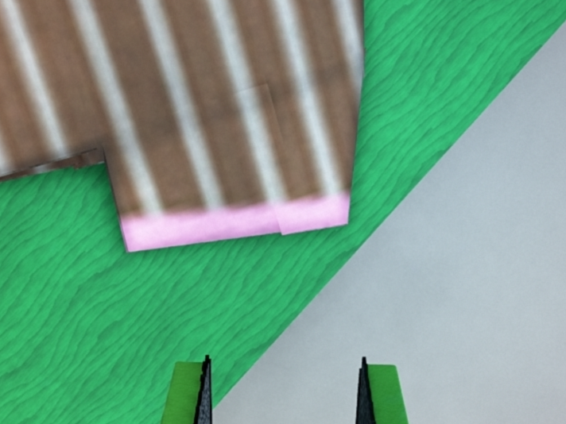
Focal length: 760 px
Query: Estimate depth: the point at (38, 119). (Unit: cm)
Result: 31.3 cm
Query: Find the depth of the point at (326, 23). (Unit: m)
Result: 0.326 m
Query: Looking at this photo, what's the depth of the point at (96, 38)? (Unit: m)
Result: 0.308 m
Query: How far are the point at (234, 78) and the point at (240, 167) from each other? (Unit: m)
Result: 0.039 m
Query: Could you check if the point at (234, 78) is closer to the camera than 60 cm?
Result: Yes
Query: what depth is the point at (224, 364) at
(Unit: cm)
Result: 36.5 cm
